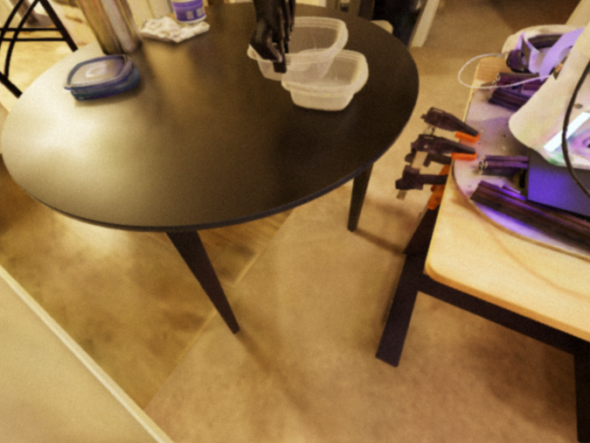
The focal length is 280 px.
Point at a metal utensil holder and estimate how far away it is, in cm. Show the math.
Position in the image: (111, 39)
Opposite edges: (89, 25), (130, 9)
Size in the image = √((130 - 89)² + (25 - 9)²) = 44 px
True size ≈ 12.7 cm
Distance from the camera = focal length · true size / size in the image = 280 · 12.7 / 44 = 80.8 cm
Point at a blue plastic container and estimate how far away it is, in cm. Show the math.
Position in the image: (100, 69)
Opposite edges: (64, 79), (131, 65)
Size in the image = √((131 - 64)² + (79 - 65)²) = 68 px
True size ≈ 17.6 cm
Distance from the camera = focal length · true size / size in the image = 280 · 17.6 / 68 = 72.5 cm
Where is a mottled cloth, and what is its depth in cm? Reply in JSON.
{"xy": [170, 34], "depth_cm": 90.0}
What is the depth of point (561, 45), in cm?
52.8
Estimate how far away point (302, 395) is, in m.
0.94
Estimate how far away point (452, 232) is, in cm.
44.6
